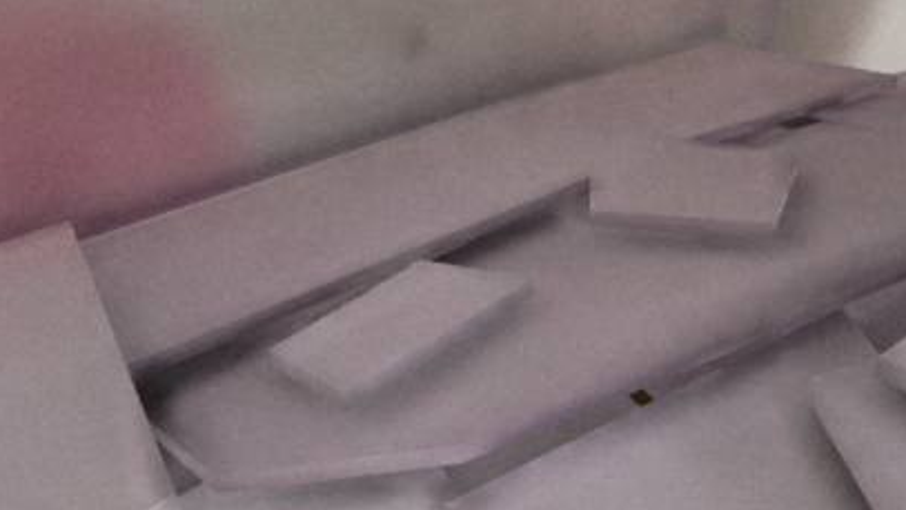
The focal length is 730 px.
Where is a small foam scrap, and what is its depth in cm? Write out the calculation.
Location: (368, 328)
Edge pixels: (300, 384), (492, 271)
Apparent size = sqrt((492 - 300)^2 + (384 - 271)^2) = 223 px
Physical size: about 3.7 cm
Depth = focal length * physical size / apparent size = 730 * 3.7 / 223 = 12.1 cm
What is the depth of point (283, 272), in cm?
12.9
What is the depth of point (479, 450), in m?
0.10
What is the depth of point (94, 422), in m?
0.09
